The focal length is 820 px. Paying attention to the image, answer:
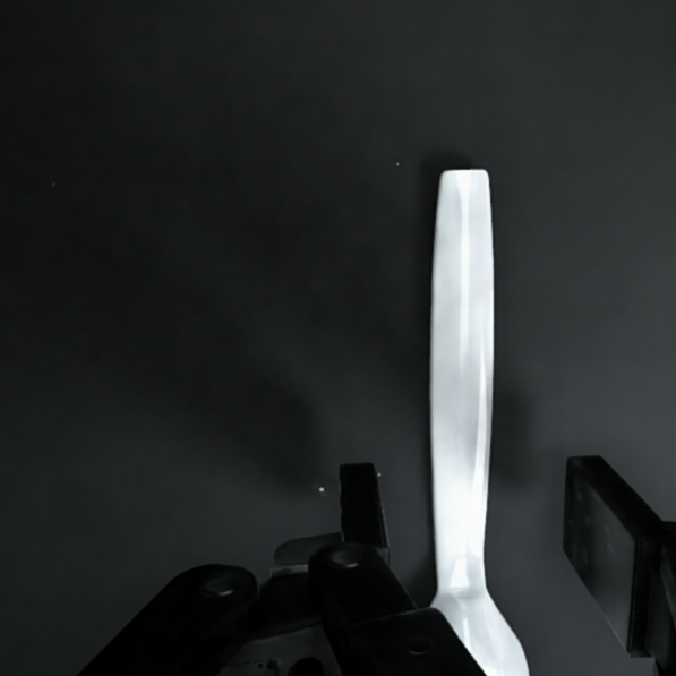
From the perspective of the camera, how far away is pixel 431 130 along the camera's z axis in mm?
161

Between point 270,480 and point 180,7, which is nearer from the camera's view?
point 180,7

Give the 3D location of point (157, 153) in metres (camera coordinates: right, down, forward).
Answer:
(-0.035, -0.036, 0.160)

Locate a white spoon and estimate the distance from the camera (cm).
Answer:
(467, 409), 17.0 cm

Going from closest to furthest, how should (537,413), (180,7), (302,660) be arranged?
1. (302,660)
2. (180,7)
3. (537,413)

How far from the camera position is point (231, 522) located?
17.8cm

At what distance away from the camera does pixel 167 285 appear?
6.52 inches

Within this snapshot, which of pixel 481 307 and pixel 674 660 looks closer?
pixel 674 660

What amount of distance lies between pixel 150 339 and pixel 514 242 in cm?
7.7

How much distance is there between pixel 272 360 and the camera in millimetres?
170

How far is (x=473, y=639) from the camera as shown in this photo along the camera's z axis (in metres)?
0.175

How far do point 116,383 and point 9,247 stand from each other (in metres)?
0.034

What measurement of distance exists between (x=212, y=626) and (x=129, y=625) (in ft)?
0.036

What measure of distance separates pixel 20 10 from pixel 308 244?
69mm

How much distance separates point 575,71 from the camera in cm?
16.0

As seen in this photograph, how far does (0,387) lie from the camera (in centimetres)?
16.8

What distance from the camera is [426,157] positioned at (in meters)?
0.163

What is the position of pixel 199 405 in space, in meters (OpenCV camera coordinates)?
(-0.029, 0.014, 0.172)
